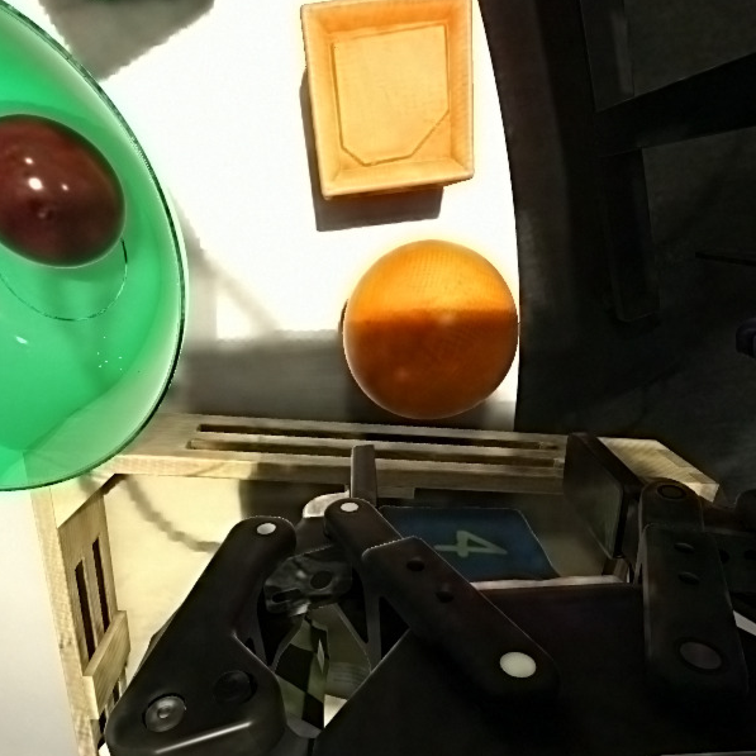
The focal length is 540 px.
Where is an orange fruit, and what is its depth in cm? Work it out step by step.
Pixel: (432, 355)
Endpoints: (431, 239), (431, 418)
Span in the image = 418 − 239 = 179 px
Actual span ≈ 6.8 cm
Depth = focal length × actual span ÷ span in the image = 540 × 6.8 ÷ 179 = 20.5 cm
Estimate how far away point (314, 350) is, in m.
0.263
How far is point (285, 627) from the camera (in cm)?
12.1
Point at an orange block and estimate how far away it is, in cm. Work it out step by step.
Pixel: (396, 84)
Endpoints: (310, 102), (473, 83)
Span in the image = √((473 − 310)² + (102 − 83)²) = 164 px
Actual span ≈ 5.3 cm
Depth = focal length × actual span ÷ span in the image = 540 × 5.3 ÷ 164 = 17.5 cm
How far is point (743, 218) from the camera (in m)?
0.952
